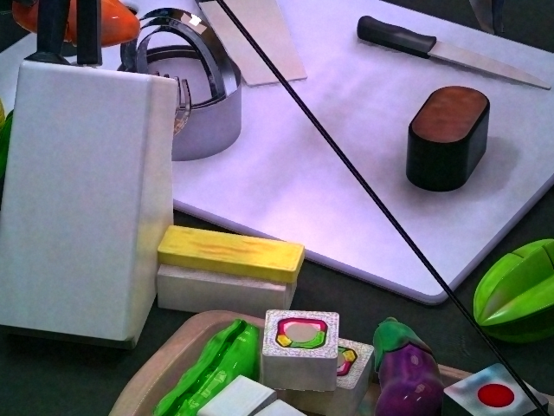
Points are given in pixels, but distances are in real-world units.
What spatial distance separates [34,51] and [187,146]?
0.163m

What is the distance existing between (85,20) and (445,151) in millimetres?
236

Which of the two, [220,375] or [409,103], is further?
[409,103]

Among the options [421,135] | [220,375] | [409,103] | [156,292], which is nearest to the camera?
[220,375]

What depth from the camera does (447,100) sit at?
3.912ft

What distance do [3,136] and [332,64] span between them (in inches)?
9.64

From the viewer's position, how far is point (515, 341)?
1061 mm

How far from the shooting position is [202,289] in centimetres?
107.4

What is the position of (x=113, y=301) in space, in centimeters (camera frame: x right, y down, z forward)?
(-8.3, 4.7, 102.6)

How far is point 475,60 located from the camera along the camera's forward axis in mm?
1290

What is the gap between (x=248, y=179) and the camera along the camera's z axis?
1181 mm

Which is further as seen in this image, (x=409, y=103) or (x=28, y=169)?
(x=409, y=103)

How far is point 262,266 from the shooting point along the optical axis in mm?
1064

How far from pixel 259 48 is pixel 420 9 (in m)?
0.782

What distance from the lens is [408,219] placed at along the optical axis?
45.25 inches

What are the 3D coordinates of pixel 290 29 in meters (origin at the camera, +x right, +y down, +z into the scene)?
(0.009, -0.117, 1.329)

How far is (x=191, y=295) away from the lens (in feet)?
3.536
